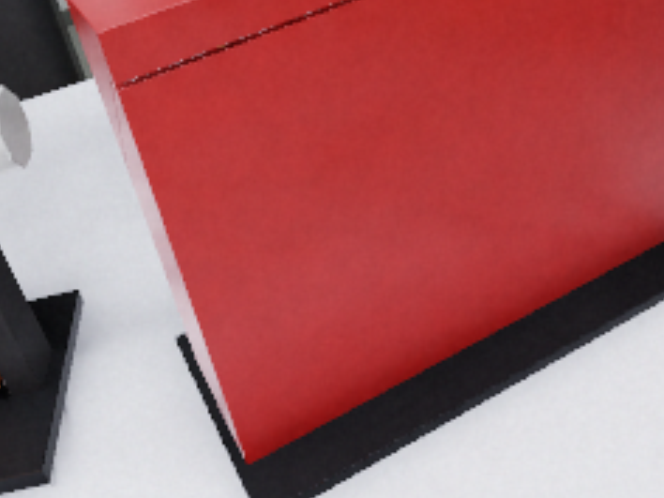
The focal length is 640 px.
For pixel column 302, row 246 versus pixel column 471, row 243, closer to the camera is pixel column 302, row 246.
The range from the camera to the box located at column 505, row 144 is 6.2 in.
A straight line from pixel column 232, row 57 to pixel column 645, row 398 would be 5.2 in long.
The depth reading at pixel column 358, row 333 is 6.5 in.
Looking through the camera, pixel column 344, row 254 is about 5.8 in away.
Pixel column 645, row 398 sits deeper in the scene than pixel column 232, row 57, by 2.7 in.
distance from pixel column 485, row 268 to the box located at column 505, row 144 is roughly 1.4 in
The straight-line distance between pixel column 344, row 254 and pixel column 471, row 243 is 1.4 in.
